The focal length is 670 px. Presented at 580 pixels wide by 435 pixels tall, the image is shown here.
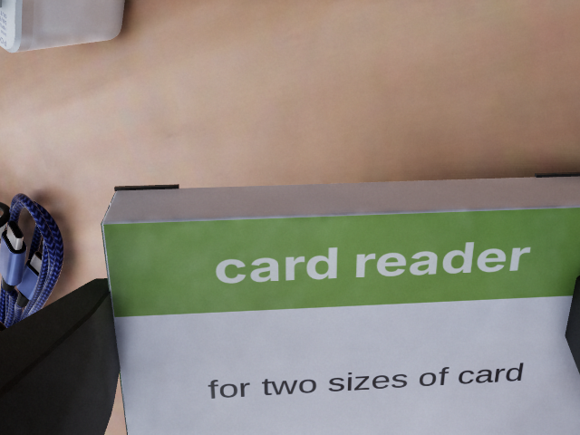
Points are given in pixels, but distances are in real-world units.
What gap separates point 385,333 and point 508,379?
0.079 ft

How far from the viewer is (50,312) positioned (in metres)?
0.092

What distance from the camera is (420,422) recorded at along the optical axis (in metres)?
0.115

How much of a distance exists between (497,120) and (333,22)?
41mm

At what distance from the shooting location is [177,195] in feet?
0.347

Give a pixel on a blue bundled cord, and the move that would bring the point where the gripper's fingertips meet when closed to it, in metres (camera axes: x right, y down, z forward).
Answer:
(13, 269), offset (-0.111, 0.003, 0.139)

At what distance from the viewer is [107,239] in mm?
97

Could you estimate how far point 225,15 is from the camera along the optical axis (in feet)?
0.523

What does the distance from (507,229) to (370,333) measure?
2.7 cm

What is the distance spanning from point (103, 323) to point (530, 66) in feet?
0.270

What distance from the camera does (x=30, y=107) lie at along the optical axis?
23.2 cm

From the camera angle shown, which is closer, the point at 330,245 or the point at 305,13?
the point at 330,245

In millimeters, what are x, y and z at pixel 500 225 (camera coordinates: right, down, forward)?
(32, 1, 101)

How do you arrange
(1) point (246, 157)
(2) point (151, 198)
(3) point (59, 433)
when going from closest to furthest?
(3) point (59, 433) < (2) point (151, 198) < (1) point (246, 157)

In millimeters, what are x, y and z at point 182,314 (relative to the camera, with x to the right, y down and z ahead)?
(-16, 15, 103)

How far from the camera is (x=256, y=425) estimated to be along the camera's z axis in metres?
0.112

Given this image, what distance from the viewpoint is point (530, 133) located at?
0.120 meters

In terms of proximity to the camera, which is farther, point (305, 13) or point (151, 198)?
point (305, 13)
